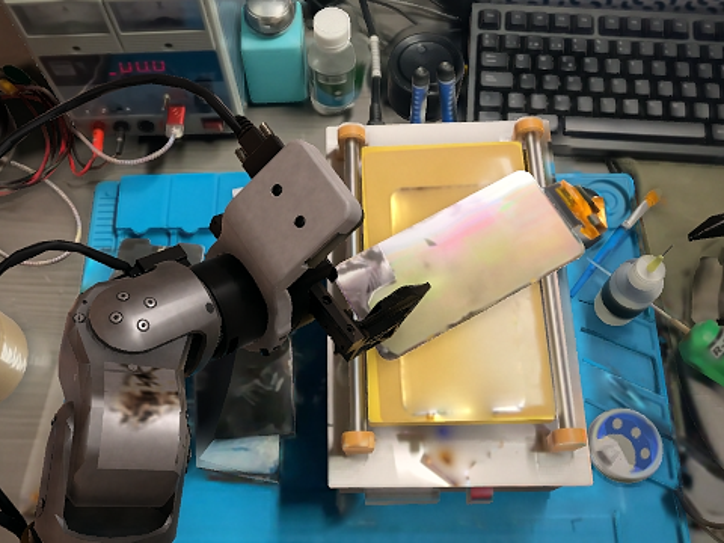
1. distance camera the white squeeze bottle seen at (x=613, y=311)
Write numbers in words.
Five hundred eighty-four millimetres
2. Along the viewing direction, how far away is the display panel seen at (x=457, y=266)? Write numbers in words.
Five hundred two millimetres
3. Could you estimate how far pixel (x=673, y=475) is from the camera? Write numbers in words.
Five hundred seventy millimetres
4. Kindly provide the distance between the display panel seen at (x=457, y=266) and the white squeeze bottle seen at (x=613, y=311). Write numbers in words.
One hundred fifty-four millimetres
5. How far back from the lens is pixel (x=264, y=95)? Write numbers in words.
Six hundred eighty-one millimetres
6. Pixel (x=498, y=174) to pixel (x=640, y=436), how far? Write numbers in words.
Two hundred twenty-three millimetres
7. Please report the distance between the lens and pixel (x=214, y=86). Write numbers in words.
Six hundred twelve millimetres
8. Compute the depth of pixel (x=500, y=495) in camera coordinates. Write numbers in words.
Five hundred sixty-five millimetres
